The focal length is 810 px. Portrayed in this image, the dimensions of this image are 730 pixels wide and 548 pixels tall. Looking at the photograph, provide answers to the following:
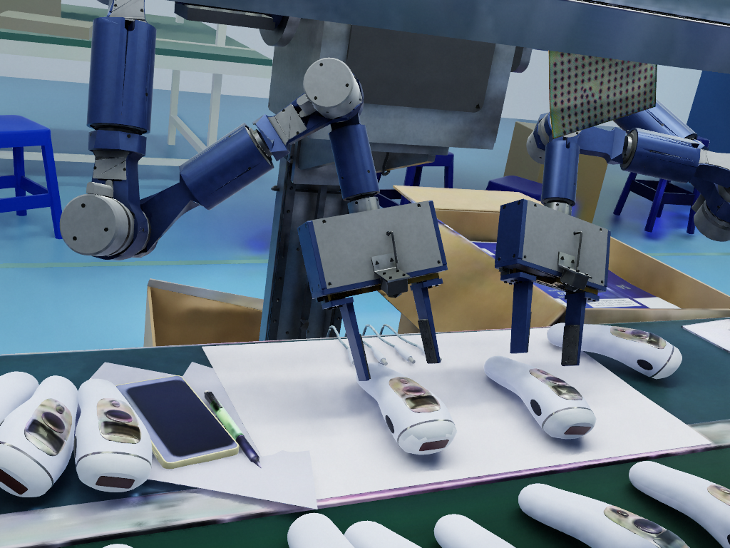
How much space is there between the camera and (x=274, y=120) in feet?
2.94

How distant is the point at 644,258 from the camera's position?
175.1cm

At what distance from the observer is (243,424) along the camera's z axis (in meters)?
0.88

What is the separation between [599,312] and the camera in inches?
52.53

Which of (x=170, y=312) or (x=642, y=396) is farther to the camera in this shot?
(x=170, y=312)

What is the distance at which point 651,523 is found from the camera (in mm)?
735

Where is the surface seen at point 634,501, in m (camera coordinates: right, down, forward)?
(0.289, 0.244, 0.866)

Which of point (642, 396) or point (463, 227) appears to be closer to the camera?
point (642, 396)

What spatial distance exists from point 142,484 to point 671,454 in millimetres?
613

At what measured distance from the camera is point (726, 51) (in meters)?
0.73

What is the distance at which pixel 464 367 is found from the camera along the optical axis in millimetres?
1097

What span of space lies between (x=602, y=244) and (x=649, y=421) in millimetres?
233

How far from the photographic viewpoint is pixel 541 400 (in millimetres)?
941

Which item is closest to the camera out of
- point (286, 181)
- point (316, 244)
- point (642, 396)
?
point (316, 244)

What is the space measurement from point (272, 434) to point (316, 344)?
23.6 centimetres

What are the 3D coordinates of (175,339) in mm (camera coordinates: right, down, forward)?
(-536, 185, 2286)

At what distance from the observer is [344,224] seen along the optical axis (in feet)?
2.92

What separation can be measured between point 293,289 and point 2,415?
0.71 metres

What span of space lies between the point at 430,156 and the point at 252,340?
3.997ft

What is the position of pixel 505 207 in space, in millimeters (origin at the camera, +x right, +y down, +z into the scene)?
(176, -83, 1010)

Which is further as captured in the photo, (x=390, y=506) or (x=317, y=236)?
(x=317, y=236)

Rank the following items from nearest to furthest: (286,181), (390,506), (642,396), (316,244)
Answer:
(390,506)
(316,244)
(642,396)
(286,181)

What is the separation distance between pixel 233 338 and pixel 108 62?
146.2 centimetres
